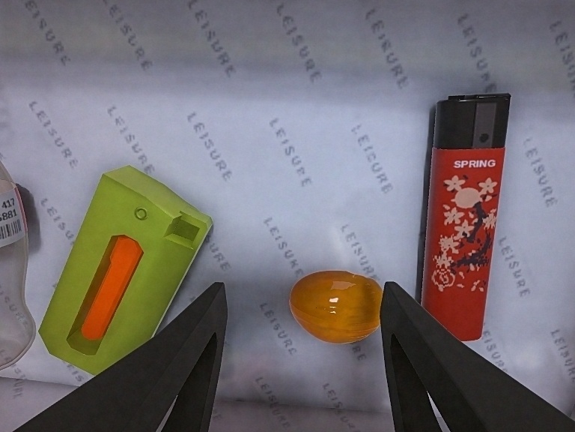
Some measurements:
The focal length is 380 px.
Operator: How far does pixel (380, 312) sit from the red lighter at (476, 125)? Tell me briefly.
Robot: Roughly 6.2 cm in a straight line.
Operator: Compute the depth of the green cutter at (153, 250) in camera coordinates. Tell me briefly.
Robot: Around 12.0 cm.
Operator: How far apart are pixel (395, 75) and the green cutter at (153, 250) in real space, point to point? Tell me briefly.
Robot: Roughly 9.4 cm in a straight line.
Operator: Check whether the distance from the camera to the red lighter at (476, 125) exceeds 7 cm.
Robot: yes
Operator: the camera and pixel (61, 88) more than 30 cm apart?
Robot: no
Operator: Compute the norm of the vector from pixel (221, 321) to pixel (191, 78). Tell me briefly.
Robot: Around 7.7 cm, point to point.
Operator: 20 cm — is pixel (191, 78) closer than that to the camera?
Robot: yes
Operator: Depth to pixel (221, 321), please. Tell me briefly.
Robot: Its depth is about 11.2 cm.
